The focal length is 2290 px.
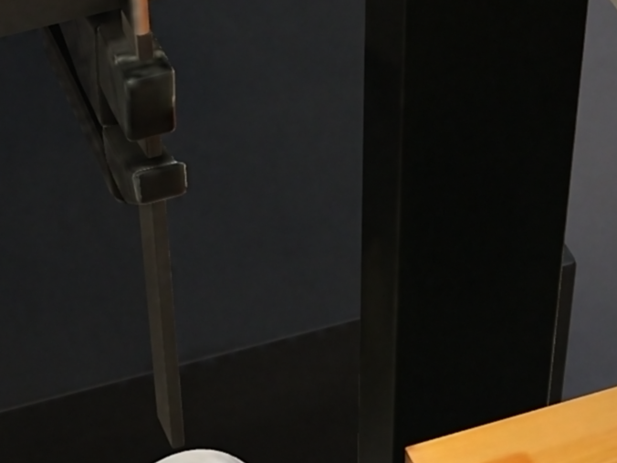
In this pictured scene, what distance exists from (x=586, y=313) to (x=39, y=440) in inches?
17.11

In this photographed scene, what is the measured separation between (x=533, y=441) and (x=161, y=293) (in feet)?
0.47

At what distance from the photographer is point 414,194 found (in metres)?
0.97

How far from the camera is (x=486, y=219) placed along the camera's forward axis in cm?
99.5

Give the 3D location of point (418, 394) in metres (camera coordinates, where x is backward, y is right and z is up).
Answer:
(-1.055, 0.051, -0.075)

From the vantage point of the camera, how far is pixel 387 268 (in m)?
1.02

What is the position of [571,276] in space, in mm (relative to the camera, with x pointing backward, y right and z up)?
(-1441, 165, -28)

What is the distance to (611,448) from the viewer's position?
75.2 cm

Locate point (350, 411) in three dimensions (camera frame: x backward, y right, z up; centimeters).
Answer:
(-145.1, 2.6, -11.4)

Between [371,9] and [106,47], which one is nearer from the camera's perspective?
[106,47]

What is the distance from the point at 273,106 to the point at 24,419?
312mm

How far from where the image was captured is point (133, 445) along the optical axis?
1401 mm

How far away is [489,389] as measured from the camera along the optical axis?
107.1 centimetres

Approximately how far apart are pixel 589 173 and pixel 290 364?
1.330 feet

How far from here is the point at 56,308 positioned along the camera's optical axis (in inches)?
55.35

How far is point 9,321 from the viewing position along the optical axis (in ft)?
4.58

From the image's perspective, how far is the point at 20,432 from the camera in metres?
1.36

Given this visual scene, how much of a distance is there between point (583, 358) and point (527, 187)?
60.3cm

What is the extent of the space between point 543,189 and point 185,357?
0.43 meters
